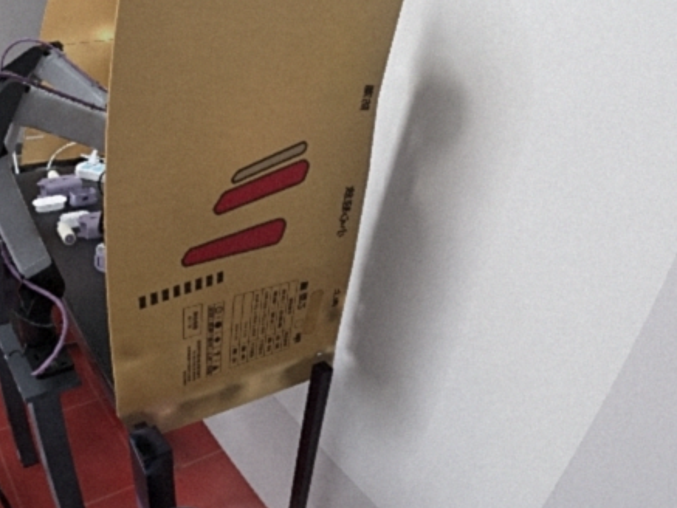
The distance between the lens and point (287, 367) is 984 mm.
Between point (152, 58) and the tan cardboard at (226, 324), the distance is 420 mm.
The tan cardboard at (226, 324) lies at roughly 845 mm from the camera.
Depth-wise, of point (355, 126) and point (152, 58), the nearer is point (152, 58).
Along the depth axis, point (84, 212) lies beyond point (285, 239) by 457 mm.
